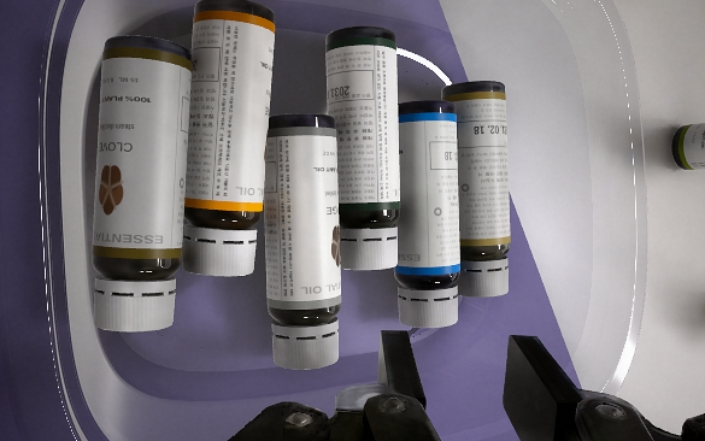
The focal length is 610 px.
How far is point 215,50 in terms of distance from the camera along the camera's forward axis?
0.547ft

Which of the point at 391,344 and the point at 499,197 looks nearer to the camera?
the point at 391,344

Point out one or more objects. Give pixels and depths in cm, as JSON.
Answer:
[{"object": "white bottle", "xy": [306, 299], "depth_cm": 18.3}]

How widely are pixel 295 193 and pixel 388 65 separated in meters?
0.052

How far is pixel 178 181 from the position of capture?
0.166 meters

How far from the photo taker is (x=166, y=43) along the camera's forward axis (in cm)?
16.0

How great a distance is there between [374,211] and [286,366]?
0.055 metres

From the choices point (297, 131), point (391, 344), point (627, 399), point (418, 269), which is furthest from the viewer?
point (627, 399)

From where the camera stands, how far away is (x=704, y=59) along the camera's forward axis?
12.83 inches

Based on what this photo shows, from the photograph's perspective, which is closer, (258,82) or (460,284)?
(258,82)

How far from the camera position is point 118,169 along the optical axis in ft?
0.516

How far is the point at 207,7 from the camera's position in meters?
0.167

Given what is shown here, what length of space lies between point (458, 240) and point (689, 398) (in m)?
0.204

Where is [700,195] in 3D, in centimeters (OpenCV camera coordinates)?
(18.7, -1.3, 32.7)

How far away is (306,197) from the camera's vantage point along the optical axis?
18.2 cm

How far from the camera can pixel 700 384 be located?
13.06 inches

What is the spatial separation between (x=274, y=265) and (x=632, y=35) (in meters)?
0.221

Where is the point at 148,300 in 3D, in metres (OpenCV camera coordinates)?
(-0.054, 0.021, 0.161)
